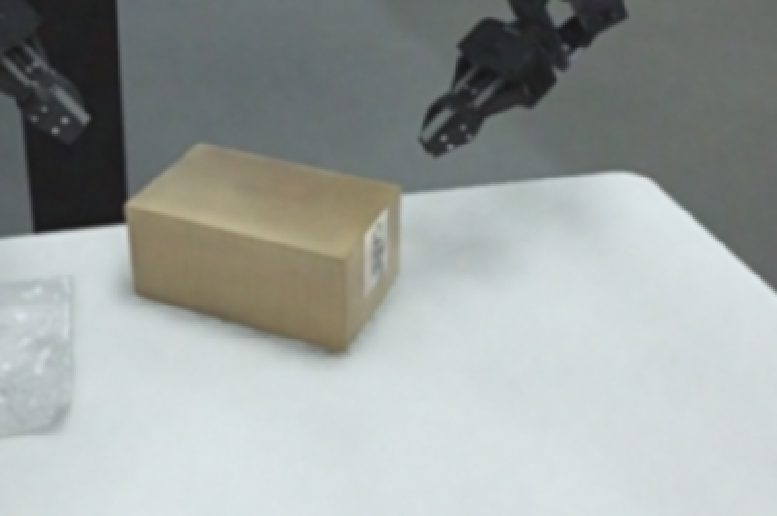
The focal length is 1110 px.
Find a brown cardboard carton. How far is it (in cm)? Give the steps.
Pixel: (270, 237)
Edge pixels: (126, 214), (398, 275)
Span in the image = sqrt((398 - 126)^2 + (275 - 214)^2) = 279 px
True span ≈ 26.4 cm
Depth = focal length * true span / span in the image = 1110 * 26.4 / 279 = 105.0 cm
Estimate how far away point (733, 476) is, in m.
0.87
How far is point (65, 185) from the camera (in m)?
1.69
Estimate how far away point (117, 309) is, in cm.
105.3
